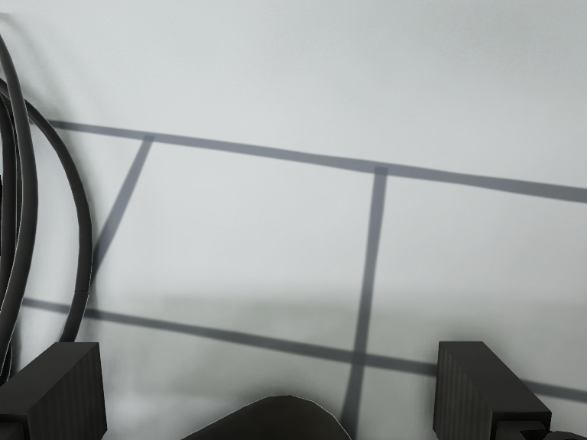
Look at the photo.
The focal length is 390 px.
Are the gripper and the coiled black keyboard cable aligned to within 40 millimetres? no
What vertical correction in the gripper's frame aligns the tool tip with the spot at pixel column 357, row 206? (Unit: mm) 28 millimetres up
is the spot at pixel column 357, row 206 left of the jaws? no
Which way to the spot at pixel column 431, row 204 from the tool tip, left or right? right
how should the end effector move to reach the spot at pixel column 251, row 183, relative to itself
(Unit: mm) 7 millimetres left, 34 millimetres up, 45 millimetres forward
